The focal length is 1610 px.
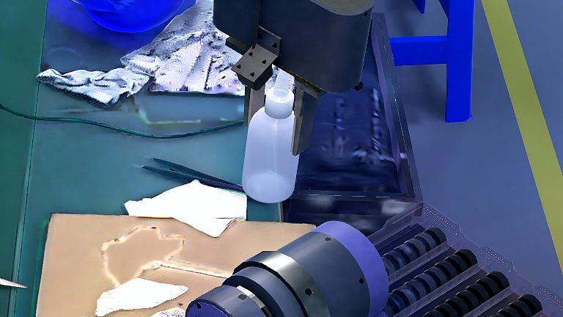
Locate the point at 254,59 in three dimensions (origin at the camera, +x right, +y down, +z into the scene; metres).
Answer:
(-0.024, -0.087, 1.409)

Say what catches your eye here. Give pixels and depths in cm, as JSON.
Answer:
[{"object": "tweezers", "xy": [185, 176], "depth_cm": 164.6}, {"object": "small grey rag", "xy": [110, 81], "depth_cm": 176.0}, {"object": "dark cord", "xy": [40, 117], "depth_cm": 166.4}, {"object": "white cloth", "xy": [190, 202], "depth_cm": 161.6}, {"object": "clear white squeeze bottle", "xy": [267, 133], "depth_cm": 146.7}]

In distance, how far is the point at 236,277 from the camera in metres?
0.859

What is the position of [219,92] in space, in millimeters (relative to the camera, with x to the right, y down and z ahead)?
(-68, -73, 1770)

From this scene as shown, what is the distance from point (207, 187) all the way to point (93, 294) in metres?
0.196

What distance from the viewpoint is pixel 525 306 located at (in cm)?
233.0

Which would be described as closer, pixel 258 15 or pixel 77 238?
pixel 258 15

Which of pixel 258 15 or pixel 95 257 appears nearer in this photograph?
pixel 258 15

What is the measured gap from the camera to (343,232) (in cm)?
88.5

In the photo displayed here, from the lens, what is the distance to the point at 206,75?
1.777 m

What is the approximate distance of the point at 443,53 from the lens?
3.105m

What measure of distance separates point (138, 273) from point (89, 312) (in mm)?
69

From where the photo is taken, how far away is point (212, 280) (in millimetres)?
1530

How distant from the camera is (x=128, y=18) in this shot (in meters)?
1.813

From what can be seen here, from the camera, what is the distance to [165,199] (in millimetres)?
1616

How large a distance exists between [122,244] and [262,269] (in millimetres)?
714

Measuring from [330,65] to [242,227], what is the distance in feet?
0.899

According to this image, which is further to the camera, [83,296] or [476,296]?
[476,296]
